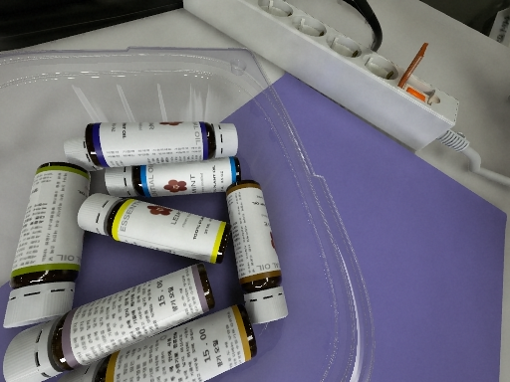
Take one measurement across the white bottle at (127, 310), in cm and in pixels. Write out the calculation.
True span ≈ 2.4 cm
Edge pixels: (119, 291), (141, 340)
Span in the image = √((141 − 119)² + (340 − 291)²) = 54 px
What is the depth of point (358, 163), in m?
0.19
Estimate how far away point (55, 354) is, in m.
0.08
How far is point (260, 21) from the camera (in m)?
0.22
